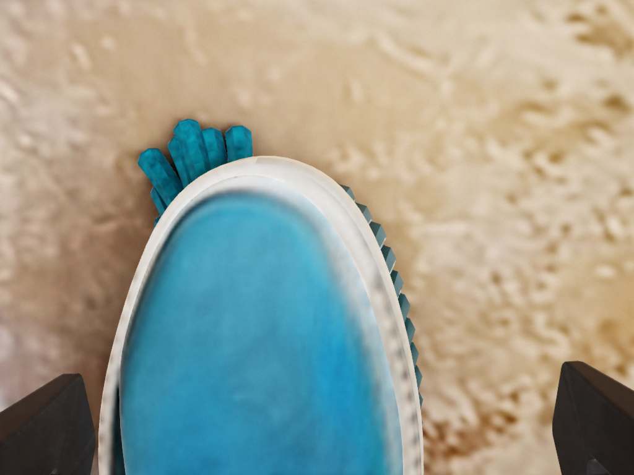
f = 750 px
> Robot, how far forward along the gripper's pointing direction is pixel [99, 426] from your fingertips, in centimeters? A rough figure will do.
2 centimeters
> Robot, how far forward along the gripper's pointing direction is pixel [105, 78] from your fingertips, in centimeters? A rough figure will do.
7 centimeters
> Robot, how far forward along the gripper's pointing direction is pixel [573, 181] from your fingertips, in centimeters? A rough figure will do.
6 centimeters
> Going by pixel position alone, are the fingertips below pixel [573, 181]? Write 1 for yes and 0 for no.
1
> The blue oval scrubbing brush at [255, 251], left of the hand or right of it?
Left
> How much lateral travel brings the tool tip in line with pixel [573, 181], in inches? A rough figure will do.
Right by 2 inches
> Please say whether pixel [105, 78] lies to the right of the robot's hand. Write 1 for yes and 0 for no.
0
